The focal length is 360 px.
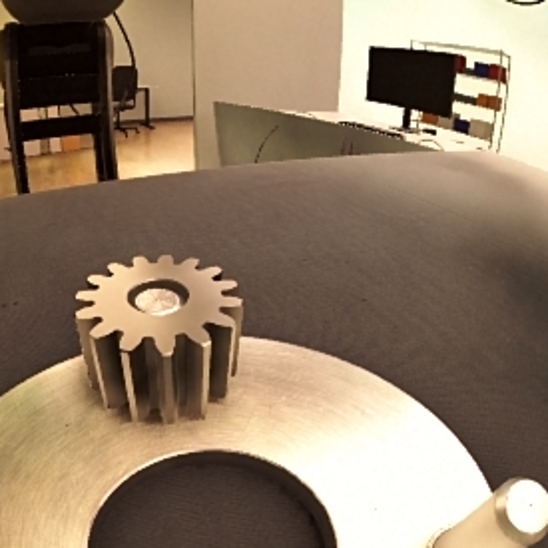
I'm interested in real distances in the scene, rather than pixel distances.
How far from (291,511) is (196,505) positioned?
2.3 cm

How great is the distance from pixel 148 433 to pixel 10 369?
0.056m

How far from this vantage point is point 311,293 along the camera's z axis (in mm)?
158

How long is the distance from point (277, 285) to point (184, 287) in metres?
0.074

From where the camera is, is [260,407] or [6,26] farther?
[6,26]

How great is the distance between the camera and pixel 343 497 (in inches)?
2.86

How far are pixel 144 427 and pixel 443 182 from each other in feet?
1.257

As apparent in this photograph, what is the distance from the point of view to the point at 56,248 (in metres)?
0.164

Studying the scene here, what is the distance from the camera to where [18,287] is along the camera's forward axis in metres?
0.130

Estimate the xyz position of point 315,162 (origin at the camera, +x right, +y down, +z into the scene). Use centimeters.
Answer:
(4.7, -11.6, 37.3)

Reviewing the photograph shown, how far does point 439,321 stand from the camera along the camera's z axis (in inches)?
5.85

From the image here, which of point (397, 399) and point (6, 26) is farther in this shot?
point (6, 26)

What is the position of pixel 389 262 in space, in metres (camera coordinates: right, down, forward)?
(0.063, -0.005, 0.192)

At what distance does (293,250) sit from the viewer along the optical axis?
0.631 feet

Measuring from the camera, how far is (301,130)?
58.19 inches

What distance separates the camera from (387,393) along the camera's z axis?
10.2 cm
